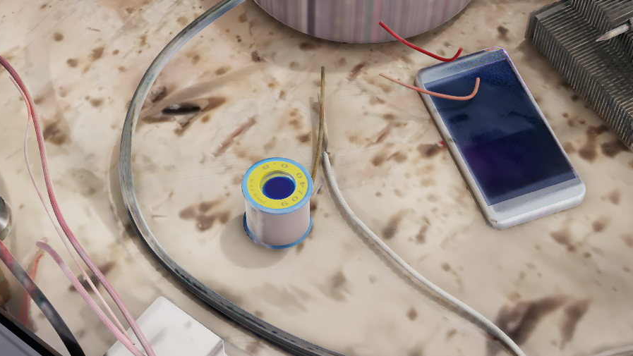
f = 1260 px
Set the gripper width for the solder wire spool: how wide is it?
(1) 73mm
(2) 44mm
=> 2
From the image, estimate how long the solder wire spool really is.
(1) 64mm
(2) 32mm
=> 1
What's the z-distance of the loose wire at (x=322, y=120) from the camera?
(1) 1962mm
(2) 925mm
(3) 436mm
(4) 205mm
=> 2
